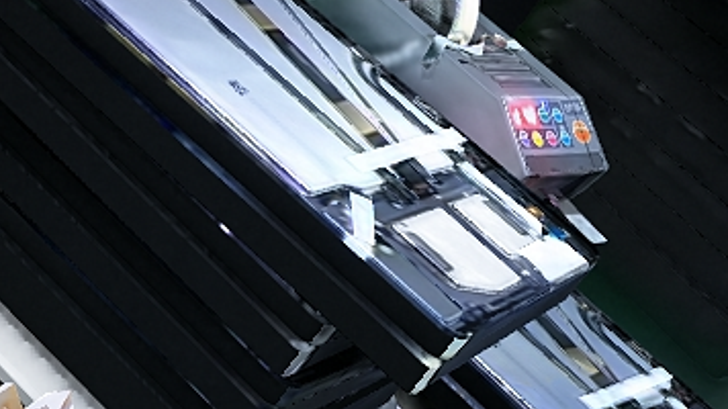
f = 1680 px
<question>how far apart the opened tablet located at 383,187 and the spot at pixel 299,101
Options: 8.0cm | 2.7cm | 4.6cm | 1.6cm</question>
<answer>4.6cm</answer>
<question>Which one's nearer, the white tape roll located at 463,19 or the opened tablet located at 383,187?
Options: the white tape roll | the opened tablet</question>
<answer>the opened tablet</answer>
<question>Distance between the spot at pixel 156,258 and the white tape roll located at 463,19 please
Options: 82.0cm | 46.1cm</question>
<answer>46.1cm</answer>
